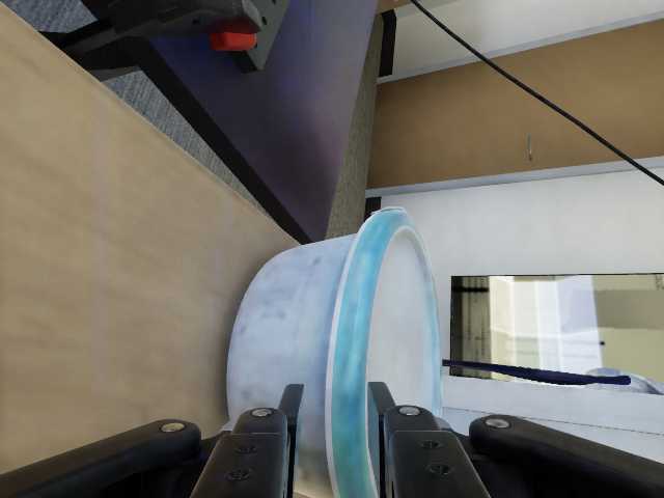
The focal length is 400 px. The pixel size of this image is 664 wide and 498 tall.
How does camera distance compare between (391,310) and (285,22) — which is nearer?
(391,310)

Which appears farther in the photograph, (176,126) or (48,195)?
(176,126)

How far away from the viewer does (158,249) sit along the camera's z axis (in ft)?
0.540

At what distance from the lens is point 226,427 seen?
10.1 centimetres

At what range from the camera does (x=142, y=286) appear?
15.7cm

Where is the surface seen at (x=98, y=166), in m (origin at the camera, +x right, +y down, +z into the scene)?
(-0.084, -0.030, 0.142)

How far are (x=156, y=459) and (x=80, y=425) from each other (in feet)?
0.249

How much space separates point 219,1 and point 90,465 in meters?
0.170

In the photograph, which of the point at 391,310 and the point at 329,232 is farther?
the point at 329,232

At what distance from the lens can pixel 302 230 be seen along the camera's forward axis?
33.6 centimetres

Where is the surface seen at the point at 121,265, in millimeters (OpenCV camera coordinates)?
(-79, 6, 149)

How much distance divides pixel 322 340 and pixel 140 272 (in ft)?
0.257

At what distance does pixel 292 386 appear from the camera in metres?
0.131

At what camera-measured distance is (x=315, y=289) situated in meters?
0.185

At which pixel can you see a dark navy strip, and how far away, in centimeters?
[550, 376], 49.3 centimeters

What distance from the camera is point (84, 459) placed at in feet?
0.234

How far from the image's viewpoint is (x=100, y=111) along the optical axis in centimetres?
14.4

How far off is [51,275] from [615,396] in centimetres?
55.4
